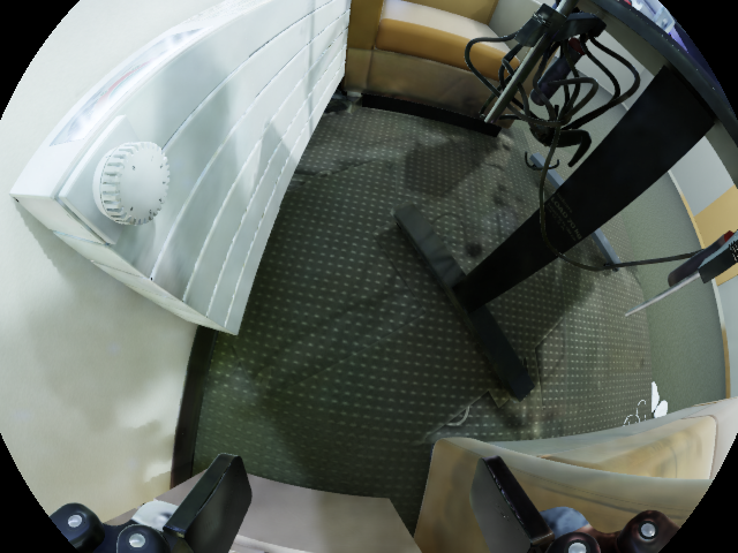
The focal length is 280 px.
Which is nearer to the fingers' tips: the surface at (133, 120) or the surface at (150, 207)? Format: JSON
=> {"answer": "surface at (150, 207)"}
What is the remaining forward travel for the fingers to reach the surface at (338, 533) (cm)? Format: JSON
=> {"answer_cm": 19.6}
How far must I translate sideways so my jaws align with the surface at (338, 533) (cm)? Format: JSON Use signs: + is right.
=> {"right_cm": -4.2}
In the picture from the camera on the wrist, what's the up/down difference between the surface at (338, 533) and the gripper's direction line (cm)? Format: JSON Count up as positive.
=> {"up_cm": -32.7}
